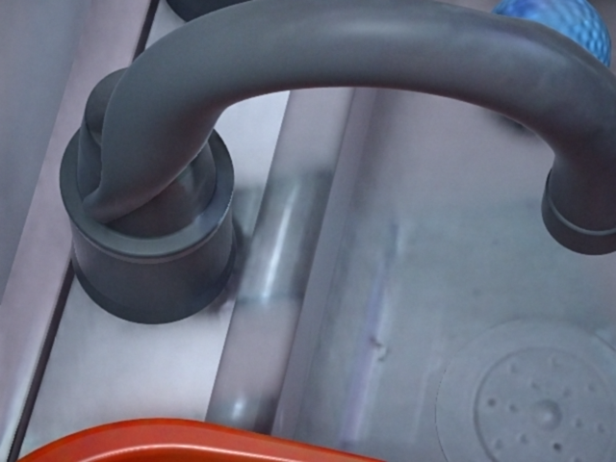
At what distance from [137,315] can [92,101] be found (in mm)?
82

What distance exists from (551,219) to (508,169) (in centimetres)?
14.2

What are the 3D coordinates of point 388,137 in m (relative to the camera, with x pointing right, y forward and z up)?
(0.025, 0.596, 0.029)

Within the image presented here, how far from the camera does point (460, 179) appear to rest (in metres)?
0.60

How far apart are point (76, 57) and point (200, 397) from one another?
0.10m

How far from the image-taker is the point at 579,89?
1.313 feet

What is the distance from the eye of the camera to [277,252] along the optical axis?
0.52 metres

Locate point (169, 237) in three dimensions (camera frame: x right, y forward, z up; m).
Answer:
(-0.033, 0.468, -0.002)

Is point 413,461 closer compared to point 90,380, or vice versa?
point 90,380

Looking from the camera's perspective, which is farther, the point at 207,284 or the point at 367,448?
the point at 367,448

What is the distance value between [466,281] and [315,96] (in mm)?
86

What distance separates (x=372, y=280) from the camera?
58.1cm

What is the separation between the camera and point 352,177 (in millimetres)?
571

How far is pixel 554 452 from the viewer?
564 mm

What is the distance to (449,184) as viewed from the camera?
23.47 inches

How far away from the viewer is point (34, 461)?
0.47 metres

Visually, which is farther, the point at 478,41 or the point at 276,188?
the point at 276,188

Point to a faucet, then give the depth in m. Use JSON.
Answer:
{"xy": [123, 153], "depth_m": 0.428}
